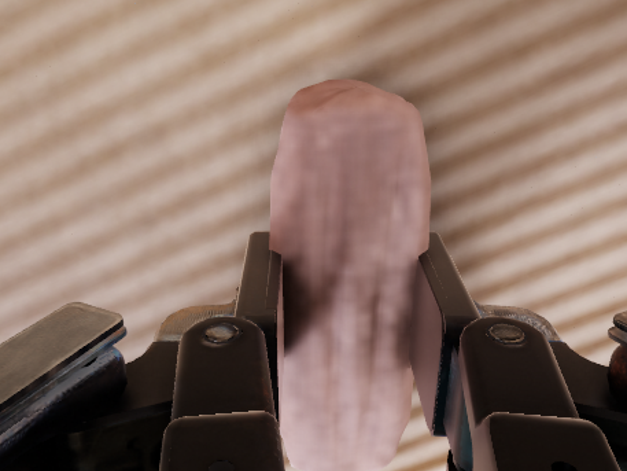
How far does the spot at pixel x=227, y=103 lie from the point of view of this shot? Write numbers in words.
one hundred thirty-one millimetres
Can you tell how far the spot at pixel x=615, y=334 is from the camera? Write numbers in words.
eighty-six millimetres
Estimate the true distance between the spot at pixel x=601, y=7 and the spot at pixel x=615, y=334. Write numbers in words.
seventy-one millimetres
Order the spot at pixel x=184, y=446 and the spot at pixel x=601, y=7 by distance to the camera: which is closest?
the spot at pixel x=184, y=446
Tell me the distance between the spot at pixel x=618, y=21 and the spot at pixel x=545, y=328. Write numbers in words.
sixty-six millimetres
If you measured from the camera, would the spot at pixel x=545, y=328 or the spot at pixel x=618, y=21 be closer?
the spot at pixel x=545, y=328
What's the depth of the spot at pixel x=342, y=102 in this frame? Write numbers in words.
one hundred six millimetres
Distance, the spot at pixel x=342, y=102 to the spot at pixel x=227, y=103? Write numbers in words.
thirty-four millimetres
